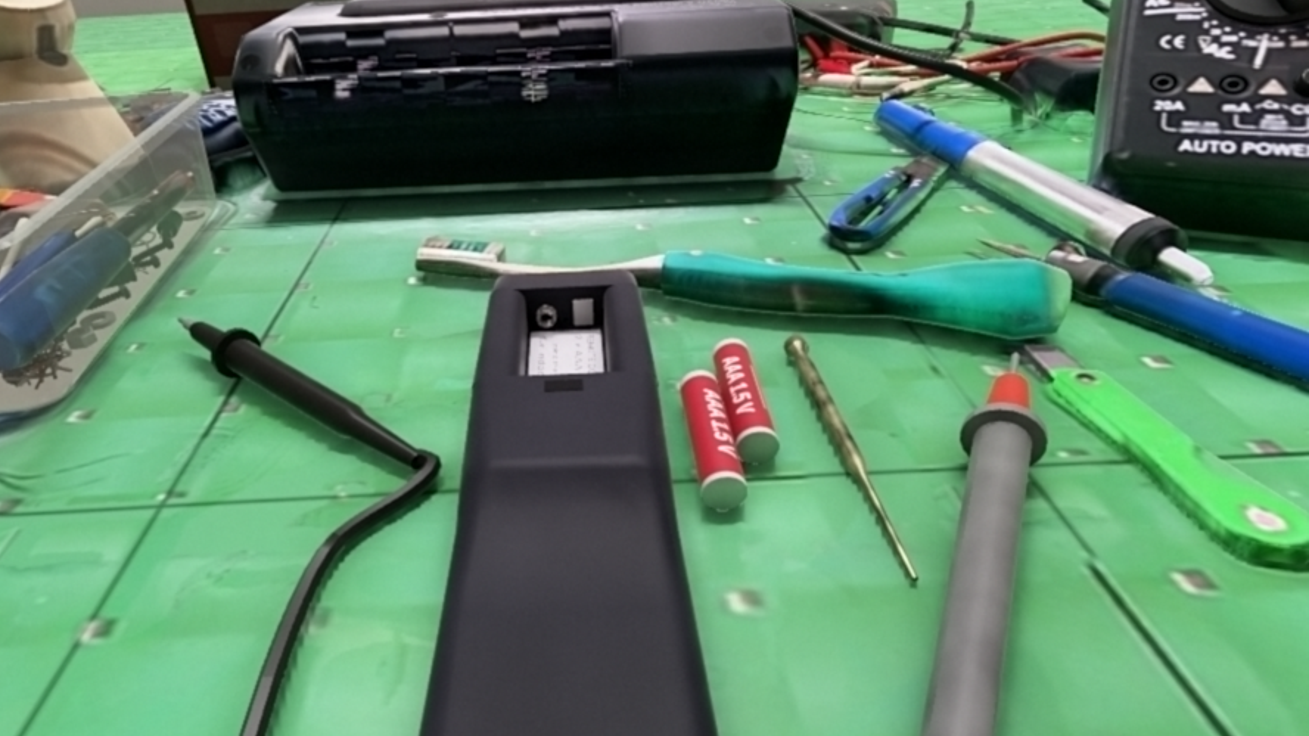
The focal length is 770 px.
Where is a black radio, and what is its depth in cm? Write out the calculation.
Pixel: (525, 86)
Opposite edges: (233, 93), (800, 69)
Size in the image = sqrt((800 - 233)^2 + (93 - 69)^2) = 568 px
Actual size ≈ 22.9 cm
Distance from the camera = focal length * actual size / size in the image = 770 * 22.9 / 568 = 31.0 cm
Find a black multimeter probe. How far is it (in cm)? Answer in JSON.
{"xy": [257, 366], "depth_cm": 21.1}
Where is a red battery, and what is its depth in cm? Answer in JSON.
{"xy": [715, 488], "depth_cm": 16.6}
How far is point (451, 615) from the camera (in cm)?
13.5
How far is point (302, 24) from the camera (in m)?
0.339
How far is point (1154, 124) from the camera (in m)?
0.265
